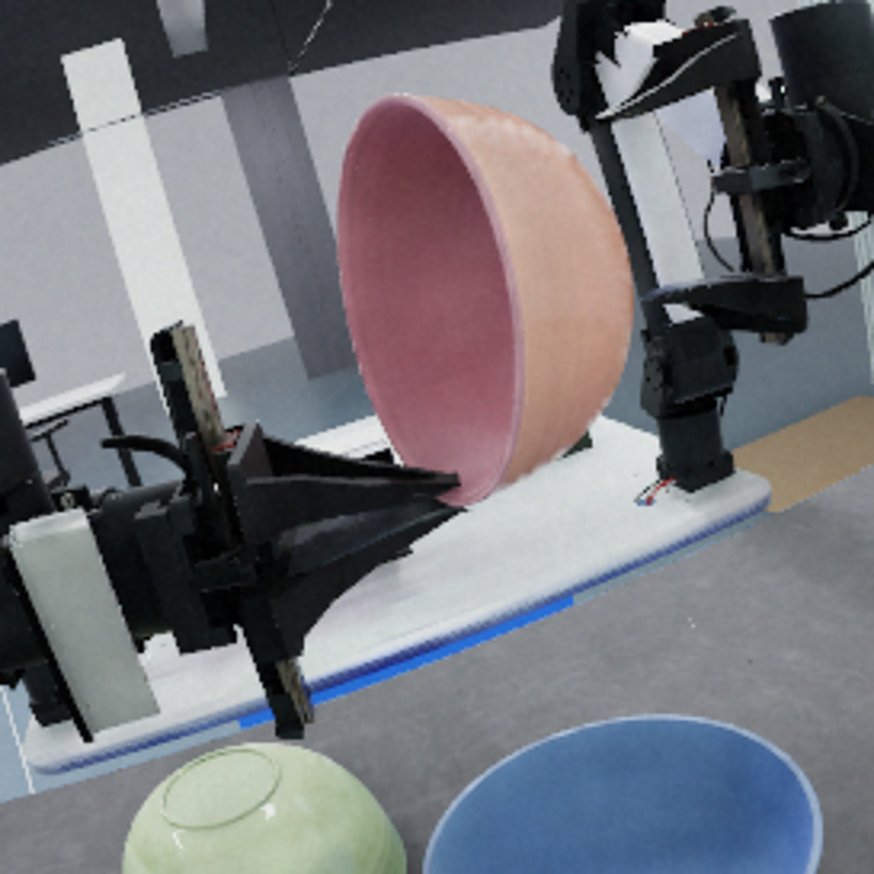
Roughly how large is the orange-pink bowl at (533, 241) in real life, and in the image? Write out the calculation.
True size ≈ 12.2 cm
Opposite edges: (456, 99), (520, 483)
Size in pixels = √((520 − 456)² + (483 − 99)²) = 389 px
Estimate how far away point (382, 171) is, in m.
0.317
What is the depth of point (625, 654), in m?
0.497
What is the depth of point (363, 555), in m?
0.293
